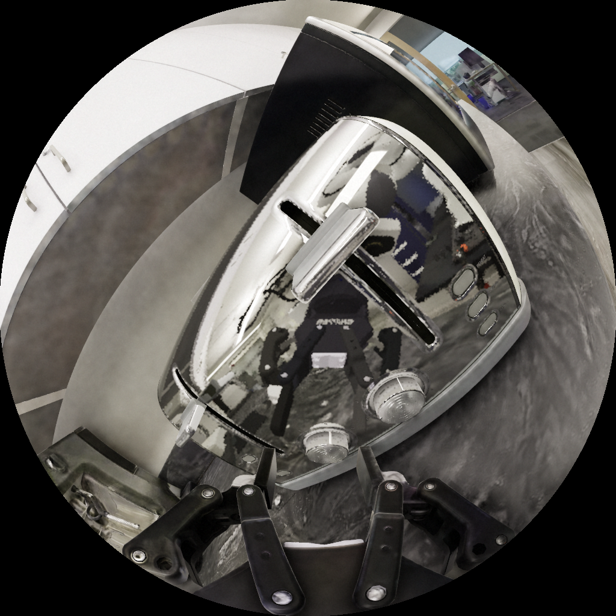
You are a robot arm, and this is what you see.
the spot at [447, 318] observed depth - 85 mm
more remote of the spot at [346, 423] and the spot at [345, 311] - The spot at [346, 423]
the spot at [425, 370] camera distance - 96 mm
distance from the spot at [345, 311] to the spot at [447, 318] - 50 mm
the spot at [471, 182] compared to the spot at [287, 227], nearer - The spot at [287, 227]
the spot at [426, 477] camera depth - 91 mm
